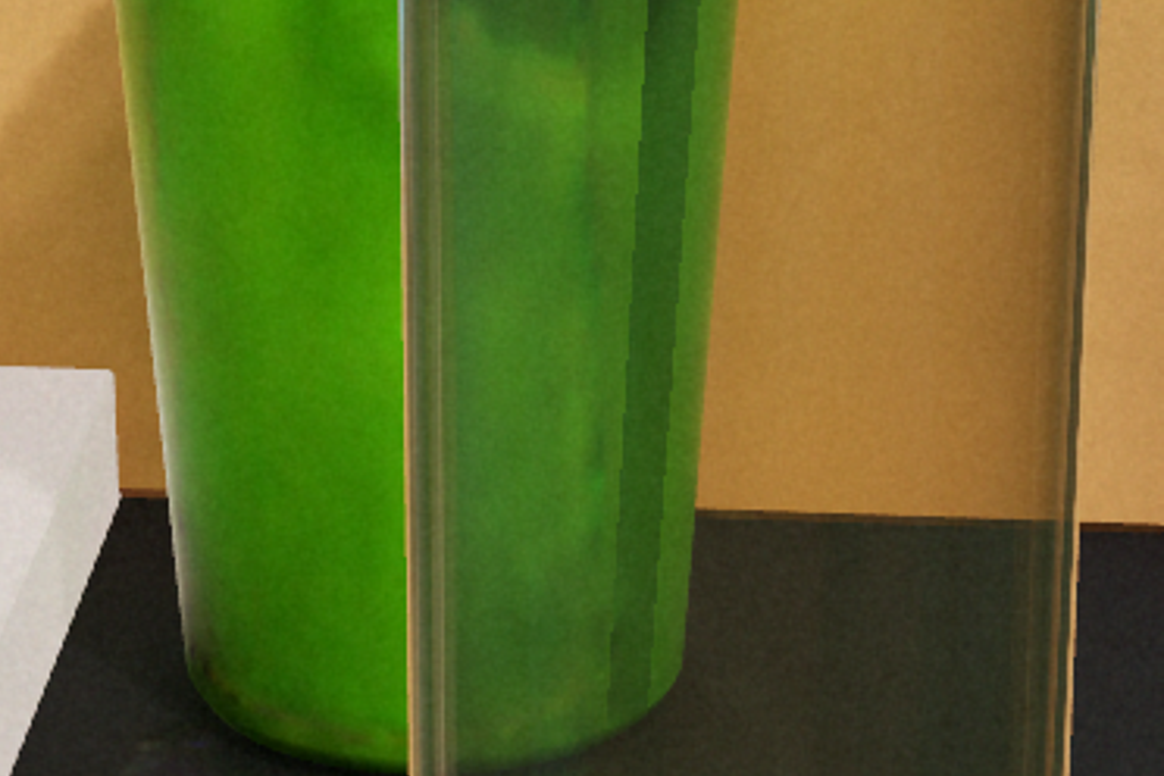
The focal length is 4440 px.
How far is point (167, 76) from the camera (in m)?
0.467
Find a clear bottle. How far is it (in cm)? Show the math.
Pixel: (765, 10)
Edge pixels: (404, 345), (1085, 345)
Span in the image = 1085 − 404 = 681 px
Physical span ≈ 6.2 cm
Distance = focal length × physical span / span in the image = 4440 × 6.2 / 681 = 40.4 cm
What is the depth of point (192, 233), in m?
0.471
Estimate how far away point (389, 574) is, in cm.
47.5
